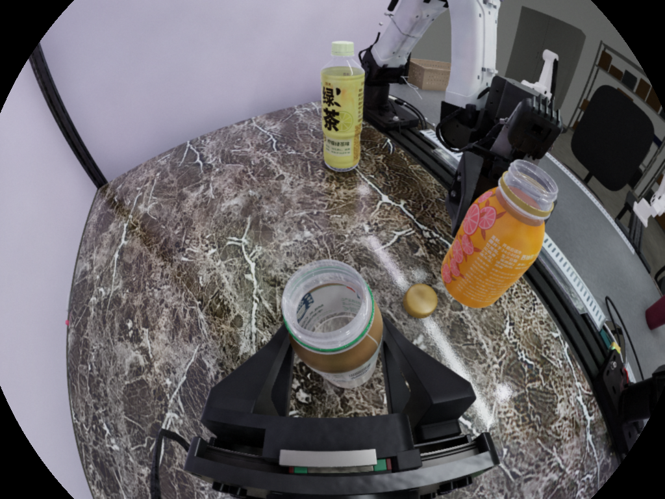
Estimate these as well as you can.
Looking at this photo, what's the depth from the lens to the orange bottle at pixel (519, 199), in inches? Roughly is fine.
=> It's roughly 4 in from the lens.
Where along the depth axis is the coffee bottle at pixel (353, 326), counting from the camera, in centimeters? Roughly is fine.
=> 9 cm.
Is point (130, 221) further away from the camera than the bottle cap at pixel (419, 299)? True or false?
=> True
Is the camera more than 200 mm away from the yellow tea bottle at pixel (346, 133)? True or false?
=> True
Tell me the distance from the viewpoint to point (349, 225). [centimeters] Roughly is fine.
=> About 34 cm from the camera.
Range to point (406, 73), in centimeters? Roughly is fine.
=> I'd say 66 cm.
